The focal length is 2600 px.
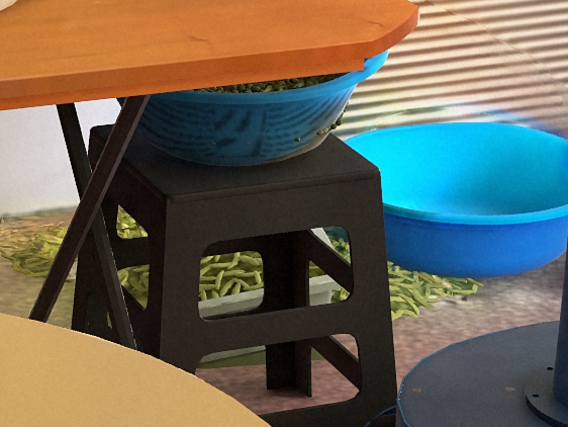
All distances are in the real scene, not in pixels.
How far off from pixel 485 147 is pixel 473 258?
0.401 meters

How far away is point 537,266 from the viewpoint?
4275 millimetres

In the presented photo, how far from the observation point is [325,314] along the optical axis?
135.19 inches

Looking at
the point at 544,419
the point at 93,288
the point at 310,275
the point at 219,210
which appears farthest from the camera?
the point at 310,275

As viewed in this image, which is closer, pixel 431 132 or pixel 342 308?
pixel 342 308

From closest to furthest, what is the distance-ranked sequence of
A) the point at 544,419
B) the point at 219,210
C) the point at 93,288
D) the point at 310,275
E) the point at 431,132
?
the point at 544,419 < the point at 219,210 < the point at 93,288 < the point at 310,275 < the point at 431,132

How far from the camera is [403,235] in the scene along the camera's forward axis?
166.03 inches

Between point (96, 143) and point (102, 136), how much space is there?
0.022 meters

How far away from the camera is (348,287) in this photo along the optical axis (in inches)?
141.14

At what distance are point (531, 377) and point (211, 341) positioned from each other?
43.3cm

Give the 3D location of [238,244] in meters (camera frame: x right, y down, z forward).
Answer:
(-0.066, 0.044, 3.721)

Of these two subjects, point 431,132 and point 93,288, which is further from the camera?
point 431,132

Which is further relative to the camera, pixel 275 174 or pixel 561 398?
pixel 275 174

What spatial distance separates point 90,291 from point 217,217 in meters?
0.335

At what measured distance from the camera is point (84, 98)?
2.796 m

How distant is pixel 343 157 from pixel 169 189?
26.4cm

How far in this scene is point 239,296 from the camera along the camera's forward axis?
3864 mm

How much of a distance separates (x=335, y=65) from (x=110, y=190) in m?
0.672

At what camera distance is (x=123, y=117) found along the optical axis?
10.305ft

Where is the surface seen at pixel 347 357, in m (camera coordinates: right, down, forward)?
(0.089, 0.202, 3.641)

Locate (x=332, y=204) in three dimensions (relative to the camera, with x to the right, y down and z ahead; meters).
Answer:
(0.063, -0.011, 3.397)

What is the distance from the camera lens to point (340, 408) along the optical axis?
3.479 metres

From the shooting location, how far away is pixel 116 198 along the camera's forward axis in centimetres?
347.3
